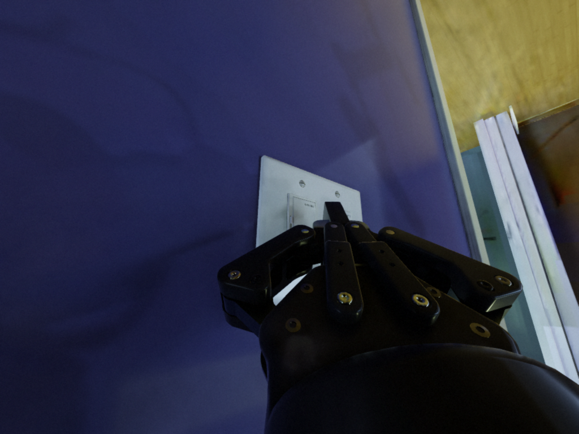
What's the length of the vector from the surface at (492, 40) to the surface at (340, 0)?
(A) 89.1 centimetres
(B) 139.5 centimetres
(B) 139.5 centimetres
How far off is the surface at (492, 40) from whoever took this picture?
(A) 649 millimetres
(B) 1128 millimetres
(B) 1128 millimetres
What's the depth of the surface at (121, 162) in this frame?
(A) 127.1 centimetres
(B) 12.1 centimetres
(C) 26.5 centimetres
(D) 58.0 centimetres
(B) 12.1 centimetres
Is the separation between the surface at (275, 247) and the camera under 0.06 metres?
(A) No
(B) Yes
(A) No
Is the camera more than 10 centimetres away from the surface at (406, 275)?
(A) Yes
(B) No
(B) No
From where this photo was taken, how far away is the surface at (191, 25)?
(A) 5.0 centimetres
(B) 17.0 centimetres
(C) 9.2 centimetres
(B) 17.0 centimetres
